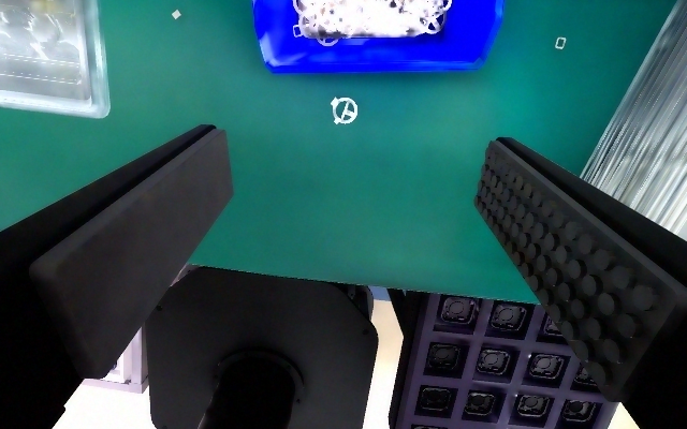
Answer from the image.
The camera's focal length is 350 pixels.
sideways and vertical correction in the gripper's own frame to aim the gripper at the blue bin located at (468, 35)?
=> Right 62 millimeters, up 31 millimeters
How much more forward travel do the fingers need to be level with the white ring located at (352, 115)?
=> 131 millimeters
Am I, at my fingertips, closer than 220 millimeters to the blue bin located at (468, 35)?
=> Yes
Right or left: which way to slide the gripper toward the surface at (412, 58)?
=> Right
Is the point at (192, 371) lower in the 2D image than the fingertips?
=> Yes
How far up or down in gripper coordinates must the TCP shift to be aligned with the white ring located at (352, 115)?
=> Down 16 millimeters
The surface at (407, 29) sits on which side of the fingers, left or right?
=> Right
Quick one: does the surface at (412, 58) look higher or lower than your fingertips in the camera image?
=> Higher
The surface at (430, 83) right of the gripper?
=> Yes
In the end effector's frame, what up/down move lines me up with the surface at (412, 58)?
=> Up 21 millimeters
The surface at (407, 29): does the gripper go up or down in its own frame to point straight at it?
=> Up
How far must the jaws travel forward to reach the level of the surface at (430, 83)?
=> 137 millimeters
